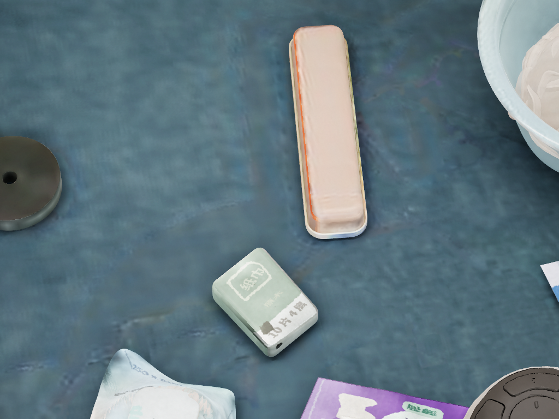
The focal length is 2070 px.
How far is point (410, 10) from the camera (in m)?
1.786
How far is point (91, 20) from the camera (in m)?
1.782
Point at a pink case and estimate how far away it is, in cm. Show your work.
Pixel: (326, 185)
Endpoints: (299, 131), (354, 126)
Size in the image = √((354 - 299)² + (131 - 126)²) = 55 px
Real size ≈ 4.5 cm
Distance = focal length × real size / size in the image = 2070 × 4.5 / 55 = 169.4 cm
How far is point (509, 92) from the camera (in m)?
1.622
